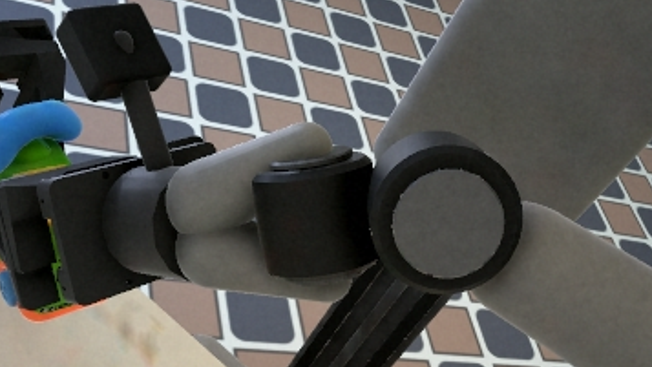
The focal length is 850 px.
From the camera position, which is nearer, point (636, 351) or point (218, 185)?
point (636, 351)

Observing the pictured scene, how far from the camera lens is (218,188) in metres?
0.394

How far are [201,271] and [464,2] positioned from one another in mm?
323

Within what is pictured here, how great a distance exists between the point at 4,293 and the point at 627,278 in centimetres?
38.0

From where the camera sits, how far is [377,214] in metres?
0.351

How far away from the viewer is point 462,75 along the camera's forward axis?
0.639 metres

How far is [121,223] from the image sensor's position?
42.1 cm

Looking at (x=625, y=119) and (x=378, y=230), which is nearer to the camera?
(x=378, y=230)

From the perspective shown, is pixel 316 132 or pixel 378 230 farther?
pixel 316 132

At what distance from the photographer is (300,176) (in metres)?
0.375

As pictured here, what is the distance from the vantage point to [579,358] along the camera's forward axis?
14.58 inches

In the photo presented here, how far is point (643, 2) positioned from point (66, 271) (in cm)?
38.7

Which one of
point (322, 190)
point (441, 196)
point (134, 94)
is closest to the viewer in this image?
point (441, 196)

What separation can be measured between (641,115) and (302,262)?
12.22 inches

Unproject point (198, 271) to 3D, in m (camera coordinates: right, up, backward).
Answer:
(-0.060, -0.042, -0.403)

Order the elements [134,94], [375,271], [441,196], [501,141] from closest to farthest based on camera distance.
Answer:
[441,196]
[134,94]
[501,141]
[375,271]

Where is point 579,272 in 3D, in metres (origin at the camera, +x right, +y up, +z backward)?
(0.108, -0.038, -0.358)

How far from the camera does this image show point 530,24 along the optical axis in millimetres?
596

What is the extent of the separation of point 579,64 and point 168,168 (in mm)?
307

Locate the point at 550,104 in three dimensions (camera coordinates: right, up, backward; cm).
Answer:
(16.1, 5.6, -61.0)

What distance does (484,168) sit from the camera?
0.347 m

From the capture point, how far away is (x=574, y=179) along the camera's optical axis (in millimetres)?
622

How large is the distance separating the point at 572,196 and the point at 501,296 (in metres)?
0.290
